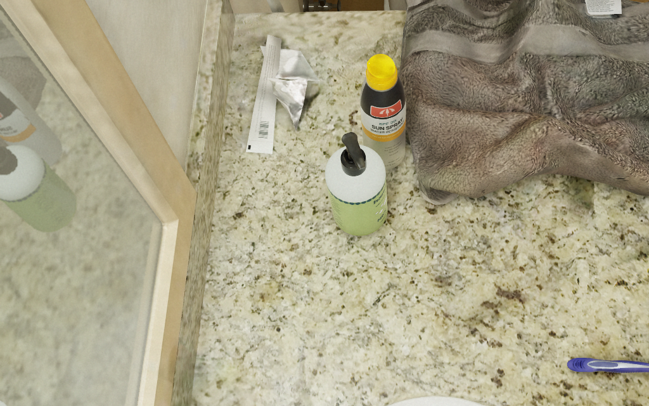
(1) Which object has the greater depth, the white wrapper at (264, 132) or the soap bottle at (348, 193)?
Solution: The white wrapper is deeper.
(2) Now find how far the purple razor at (580, 366) is from the white wrapper at (264, 132). Round it.
Solution: Close to 47 cm.
(3) Is the spray can at (385, 91) or is point (541, 184) the farther one from the camera?
Solution: Farther: point (541, 184)
(4) quick check: point (51, 4) or point (484, 181) closer to cam?
Solution: Point (51, 4) sits closer.
(5) How far back from the lens is the purple razor at (580, 366)? Round it.
Solution: Its depth is about 83 cm.
(6) At what distance from the camera does point (549, 84) appear? Round it.
Solution: Its depth is about 95 cm.
